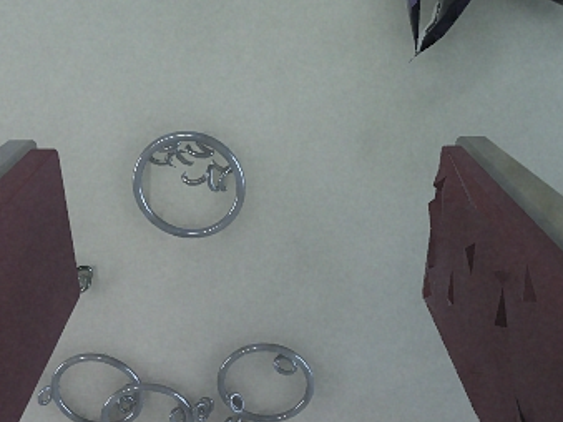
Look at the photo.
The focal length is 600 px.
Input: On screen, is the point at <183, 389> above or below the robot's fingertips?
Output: Below
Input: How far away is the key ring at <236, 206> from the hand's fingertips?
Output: Around 6.1 cm
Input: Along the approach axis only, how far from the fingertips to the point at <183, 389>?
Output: Around 5.8 cm
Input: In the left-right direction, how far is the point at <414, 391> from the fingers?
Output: 4.4 cm right
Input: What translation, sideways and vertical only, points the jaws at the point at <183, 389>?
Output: 1.8 cm left, 7.8 cm down
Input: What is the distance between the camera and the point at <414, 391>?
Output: Around 16.1 cm
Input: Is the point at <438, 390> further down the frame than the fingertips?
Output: Yes
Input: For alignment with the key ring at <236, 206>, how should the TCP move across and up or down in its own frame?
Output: 0.3 cm left, 2.3 cm down
